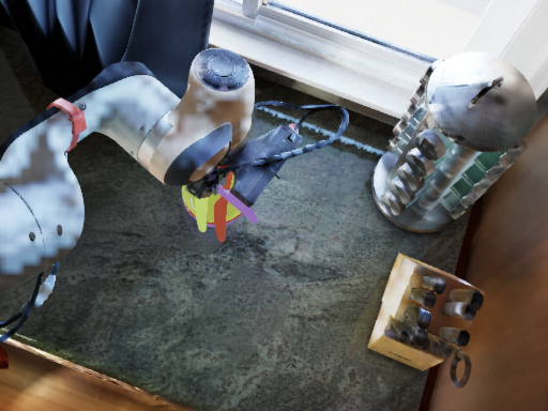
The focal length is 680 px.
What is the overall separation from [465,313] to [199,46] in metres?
0.584

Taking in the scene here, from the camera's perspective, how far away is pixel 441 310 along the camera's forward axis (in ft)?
3.273

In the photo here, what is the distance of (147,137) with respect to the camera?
0.822m

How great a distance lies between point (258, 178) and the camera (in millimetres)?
967

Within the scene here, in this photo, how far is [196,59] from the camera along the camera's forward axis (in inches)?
32.52

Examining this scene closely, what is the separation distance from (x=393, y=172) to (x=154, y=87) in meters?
0.532

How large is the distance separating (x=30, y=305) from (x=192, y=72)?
0.332m

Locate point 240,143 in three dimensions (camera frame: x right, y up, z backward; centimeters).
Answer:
(-4.7, 8.6, -94.5)

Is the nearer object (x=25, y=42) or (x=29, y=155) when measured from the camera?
(x=29, y=155)

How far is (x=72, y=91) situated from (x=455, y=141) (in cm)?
72.4

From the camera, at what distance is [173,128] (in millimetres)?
818

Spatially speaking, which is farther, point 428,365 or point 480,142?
point 428,365

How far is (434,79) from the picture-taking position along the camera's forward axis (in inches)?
38.80

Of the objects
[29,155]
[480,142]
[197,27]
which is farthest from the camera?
[197,27]

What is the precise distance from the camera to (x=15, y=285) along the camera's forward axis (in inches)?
25.37

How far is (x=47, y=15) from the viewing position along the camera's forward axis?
4.064ft

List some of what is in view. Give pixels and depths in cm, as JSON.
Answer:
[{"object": "red-orange utensil", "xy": [217, 206], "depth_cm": 116.8}, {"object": "wooden knife block", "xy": [432, 328], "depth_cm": 99.9}]

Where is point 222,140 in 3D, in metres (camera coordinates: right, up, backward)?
(-0.065, 0.081, -0.844)
